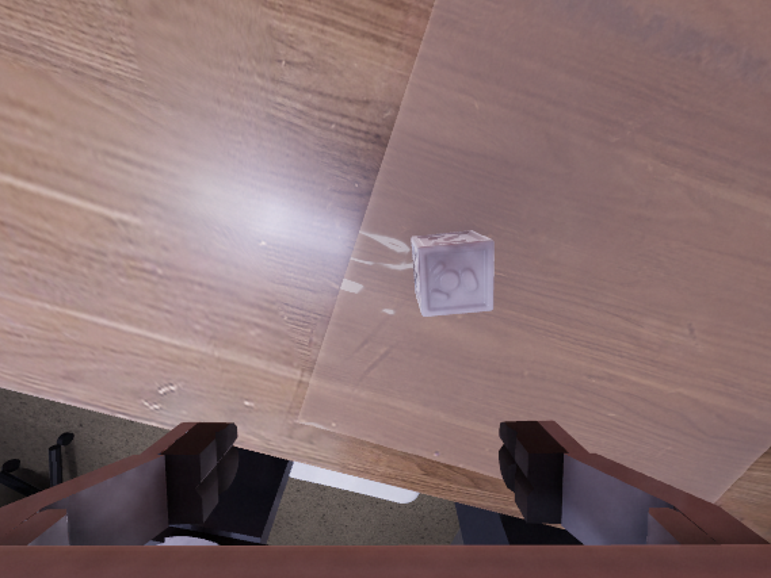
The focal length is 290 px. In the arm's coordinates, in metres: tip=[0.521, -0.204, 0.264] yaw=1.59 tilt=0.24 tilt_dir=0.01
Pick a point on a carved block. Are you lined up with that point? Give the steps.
Carved block: pixel (450, 264)
Going straight down, the gripper lands at: (379, 276)
Error right in the picture ~ 0.050 m
Error up in the picture ~ 0.023 m
Picture right, in the arm's axes = (cos(yaw), sin(yaw)) = (cos(1.59), sin(1.59)) = (-0.019, 1.000)
Picture up, in the arm's axes = (-sin(yaw), cos(yaw)) = (-1.000, -0.019)
Move = error right * picture right + error up * picture up = 0.050 * (-0.019, 1.000) + 0.023 * (-1.000, -0.019) = (-0.024, 0.050) m
New position = tip + move = (0.521, -0.204) + (-0.024, 0.050) = (0.497, -0.154) m
Length of the move = sqrt((-0.024)**2 + 0.050**2) = 0.055 m
Lined up (within 0.02 m)? 0.055 >= 0.02, so no
